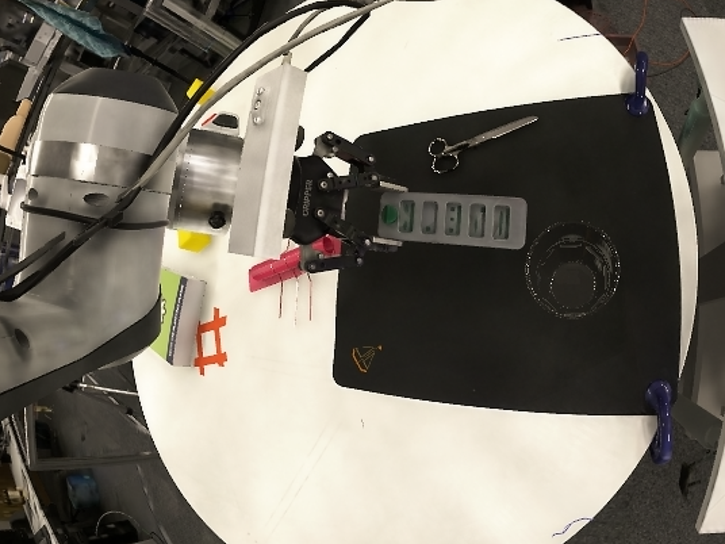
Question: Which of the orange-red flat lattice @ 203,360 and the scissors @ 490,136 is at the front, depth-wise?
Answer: The scissors is closest.

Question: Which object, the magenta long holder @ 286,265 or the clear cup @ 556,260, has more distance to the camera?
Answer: Farther: the magenta long holder

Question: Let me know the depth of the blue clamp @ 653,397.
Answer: Looks like 11.5 inches.

